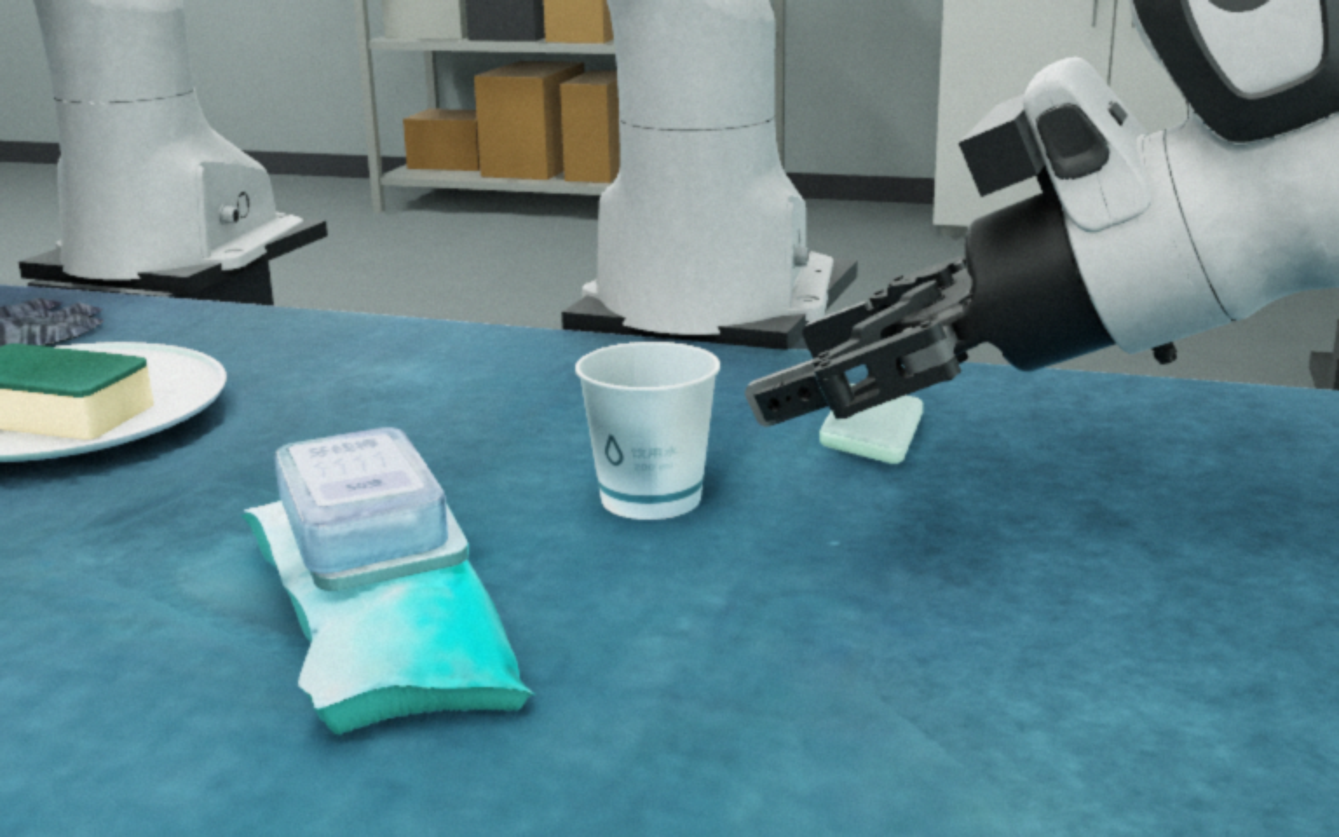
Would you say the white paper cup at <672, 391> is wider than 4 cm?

Yes

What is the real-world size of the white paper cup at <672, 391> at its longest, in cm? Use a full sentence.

The longest measurement of the white paper cup at <672, 391> is around 9.9 cm.

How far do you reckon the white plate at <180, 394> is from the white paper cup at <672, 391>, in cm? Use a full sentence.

The distance from the white plate at <180, 394> to the white paper cup at <672, 391> is 37.1 cm.

